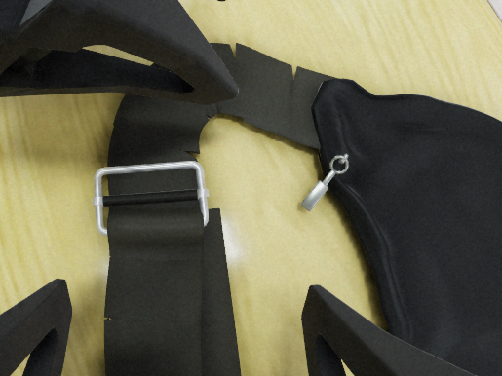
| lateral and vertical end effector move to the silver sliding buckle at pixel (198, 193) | right by 0.004 meters / up by 0.007 meters |
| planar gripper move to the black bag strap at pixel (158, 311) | left by 0.012 meters / down by 0.029 meters |
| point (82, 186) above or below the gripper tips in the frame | above |
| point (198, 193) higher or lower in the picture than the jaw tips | higher |
